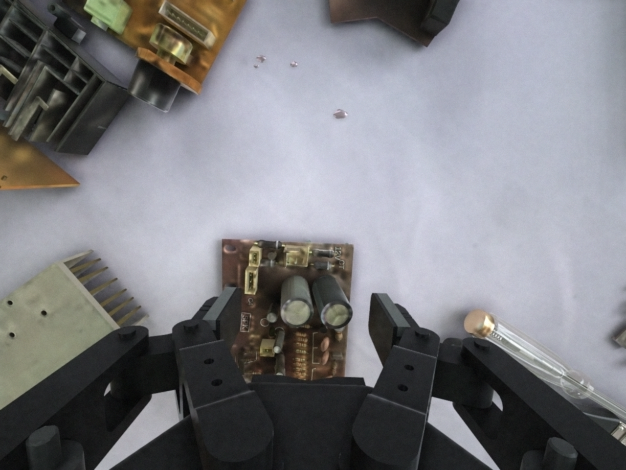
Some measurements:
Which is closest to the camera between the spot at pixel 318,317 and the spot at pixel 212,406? spot at pixel 212,406
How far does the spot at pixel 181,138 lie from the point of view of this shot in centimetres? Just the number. 16.9
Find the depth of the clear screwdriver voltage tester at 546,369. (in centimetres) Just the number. 18.0
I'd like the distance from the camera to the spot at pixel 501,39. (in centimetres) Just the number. 16.0
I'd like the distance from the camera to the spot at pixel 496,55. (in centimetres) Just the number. 16.2
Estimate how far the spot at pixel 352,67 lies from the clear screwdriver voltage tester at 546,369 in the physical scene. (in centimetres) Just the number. 20.6
